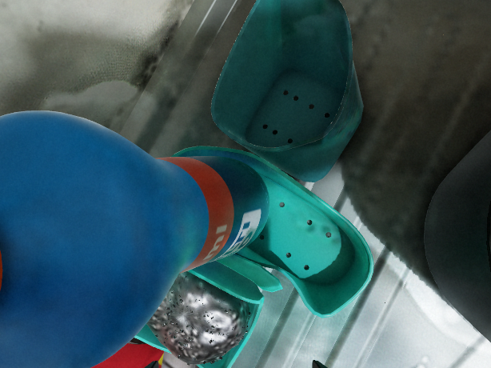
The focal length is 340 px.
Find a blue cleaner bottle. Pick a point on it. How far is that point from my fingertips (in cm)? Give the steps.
Where the fingertips would meet: at (235, 362), depth ≈ 17.1 cm
Blue cleaner bottle: at (93, 262), depth ≈ 7.0 cm
Ahead = object depth - fingertip depth = 7.0 - 17.1 = -10.1 cm
Right of the fingertips ≈ -3.0 cm
Down from the fingertips ≈ -7.0 cm
Straight-line distance = √(ahead² + right² + down²) = √((-10.1)² + (-3.0)² + (-7.0)²) = 12.6 cm
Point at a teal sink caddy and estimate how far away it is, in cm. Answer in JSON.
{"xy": [283, 46], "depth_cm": 25.7}
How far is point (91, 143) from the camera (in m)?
0.075
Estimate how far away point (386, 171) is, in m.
0.266
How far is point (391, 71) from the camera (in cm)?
26.7
